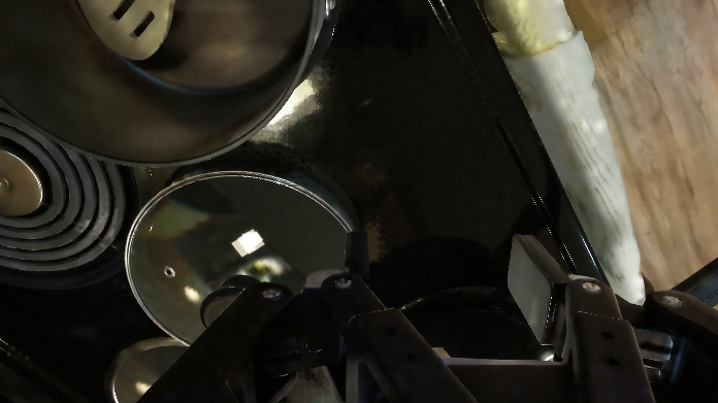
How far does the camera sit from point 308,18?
311mm

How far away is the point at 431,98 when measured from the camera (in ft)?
1.165

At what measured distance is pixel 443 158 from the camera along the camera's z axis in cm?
37.9

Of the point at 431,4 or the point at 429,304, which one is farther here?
the point at 429,304

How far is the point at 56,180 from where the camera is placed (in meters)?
0.376

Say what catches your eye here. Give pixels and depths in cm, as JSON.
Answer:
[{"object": "wooden spoon", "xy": [115, 29], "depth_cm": 30.4}]

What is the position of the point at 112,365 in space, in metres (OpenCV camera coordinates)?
(-0.254, 0.170, 0.476)

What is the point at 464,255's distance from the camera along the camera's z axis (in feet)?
1.395

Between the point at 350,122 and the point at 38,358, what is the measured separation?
417 millimetres

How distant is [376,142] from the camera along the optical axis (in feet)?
1.222

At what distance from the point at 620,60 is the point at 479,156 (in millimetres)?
1098

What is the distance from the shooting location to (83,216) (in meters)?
0.391

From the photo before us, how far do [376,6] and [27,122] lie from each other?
0.223m

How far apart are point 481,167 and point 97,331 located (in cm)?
41.0

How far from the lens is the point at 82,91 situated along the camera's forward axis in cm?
27.3

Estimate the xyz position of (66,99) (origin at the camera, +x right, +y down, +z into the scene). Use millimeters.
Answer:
(-163, -57, 259)

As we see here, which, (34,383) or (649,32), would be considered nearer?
(34,383)

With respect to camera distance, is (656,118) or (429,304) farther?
(656,118)
